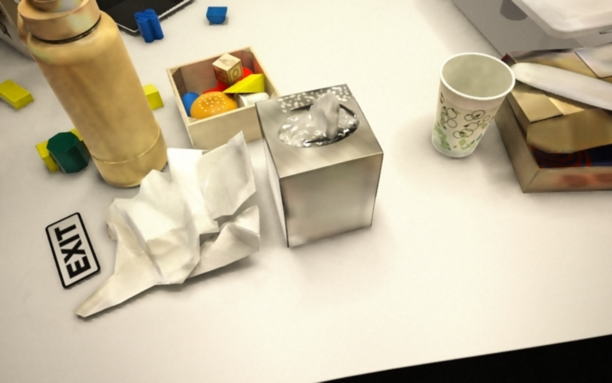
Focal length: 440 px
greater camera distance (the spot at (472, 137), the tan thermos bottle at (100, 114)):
the spot at (472, 137)
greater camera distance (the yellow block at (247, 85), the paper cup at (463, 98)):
the yellow block
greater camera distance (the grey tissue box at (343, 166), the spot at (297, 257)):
the spot at (297, 257)
